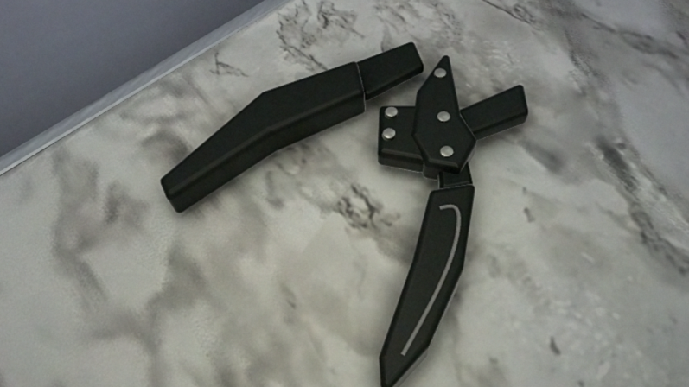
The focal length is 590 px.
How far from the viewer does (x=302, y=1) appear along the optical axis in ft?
1.05

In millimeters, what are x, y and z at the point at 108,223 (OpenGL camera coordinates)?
(-104, -13, -258)

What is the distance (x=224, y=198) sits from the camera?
0.26 metres

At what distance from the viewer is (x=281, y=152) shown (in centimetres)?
27.1

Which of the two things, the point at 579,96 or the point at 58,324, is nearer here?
the point at 58,324

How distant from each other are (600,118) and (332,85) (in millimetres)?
122

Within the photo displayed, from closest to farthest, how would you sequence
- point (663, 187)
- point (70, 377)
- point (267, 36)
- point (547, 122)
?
point (70, 377) < point (663, 187) < point (547, 122) < point (267, 36)

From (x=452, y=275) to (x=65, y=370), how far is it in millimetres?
153

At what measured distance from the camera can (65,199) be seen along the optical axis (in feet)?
0.87

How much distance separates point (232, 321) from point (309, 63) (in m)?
0.14

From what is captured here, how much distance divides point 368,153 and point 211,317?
0.324 ft

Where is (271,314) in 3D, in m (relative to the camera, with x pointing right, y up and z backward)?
(-0.029, -0.048, -0.232)

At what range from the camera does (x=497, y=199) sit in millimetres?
250

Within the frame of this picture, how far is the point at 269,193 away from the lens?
0.26 m

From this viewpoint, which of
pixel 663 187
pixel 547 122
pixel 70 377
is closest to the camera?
pixel 70 377

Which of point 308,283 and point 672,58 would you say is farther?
point 672,58

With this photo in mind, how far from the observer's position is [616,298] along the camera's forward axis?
0.23m

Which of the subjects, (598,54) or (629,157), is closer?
(629,157)

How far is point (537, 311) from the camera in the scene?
0.23 meters

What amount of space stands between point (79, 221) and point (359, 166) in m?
0.13

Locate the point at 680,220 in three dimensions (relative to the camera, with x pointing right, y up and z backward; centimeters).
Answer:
(13.5, -1.1, -24.0)

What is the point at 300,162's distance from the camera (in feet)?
0.88

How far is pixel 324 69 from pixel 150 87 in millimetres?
89
